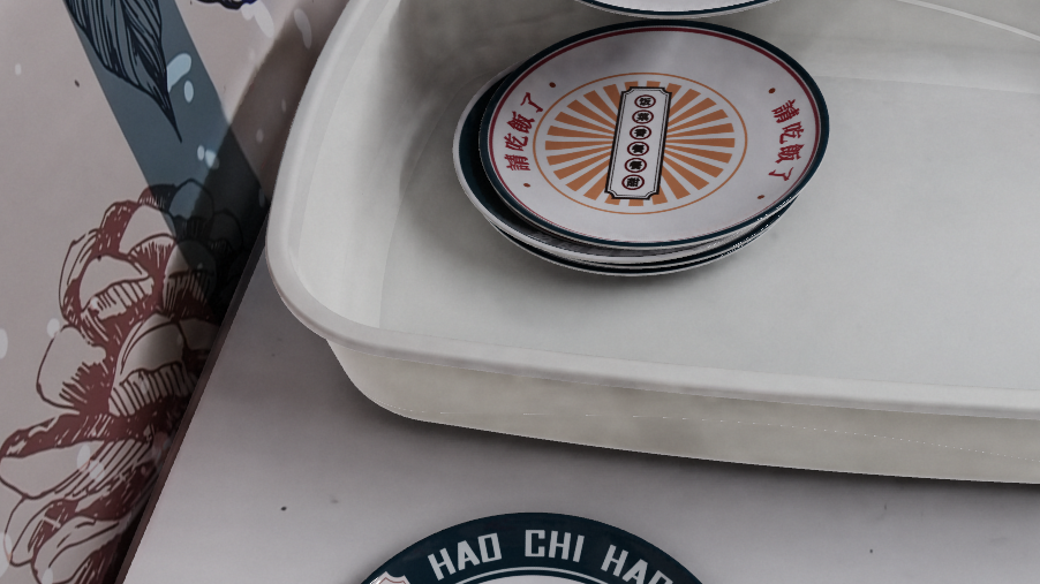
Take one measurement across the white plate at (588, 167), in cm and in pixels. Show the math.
Physical size ≈ 17.9 cm
Edges: (479, 134), (829, 134)
Size in the image = 829 - 479 = 350 px
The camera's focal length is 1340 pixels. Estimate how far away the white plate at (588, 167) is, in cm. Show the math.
Distance = focal length · physical size / size in the image = 1340 · 17.9 / 350 = 68.5 cm
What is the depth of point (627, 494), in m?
0.596
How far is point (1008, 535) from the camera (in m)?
0.571
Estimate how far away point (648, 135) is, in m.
0.707
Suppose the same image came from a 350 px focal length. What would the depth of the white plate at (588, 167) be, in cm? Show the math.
Distance = focal length · physical size / size in the image = 350 · 17.9 / 350 = 17.9 cm
